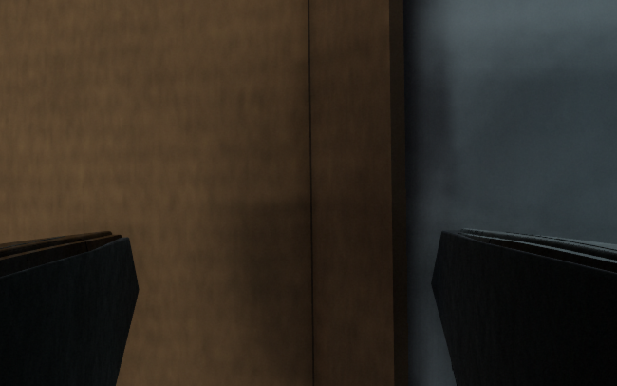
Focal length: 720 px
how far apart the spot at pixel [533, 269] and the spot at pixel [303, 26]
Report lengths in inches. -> That's roughly 2.9 in.
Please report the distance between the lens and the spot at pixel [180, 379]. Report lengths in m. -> Close to 0.137 m.
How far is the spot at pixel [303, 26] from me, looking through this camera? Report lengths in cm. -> Roughly 12.6 cm.
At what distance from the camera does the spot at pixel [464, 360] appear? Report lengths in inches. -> I'd say 3.6 in.
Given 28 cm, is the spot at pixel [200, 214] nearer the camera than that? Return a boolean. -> True
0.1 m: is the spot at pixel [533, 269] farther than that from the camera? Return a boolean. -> False
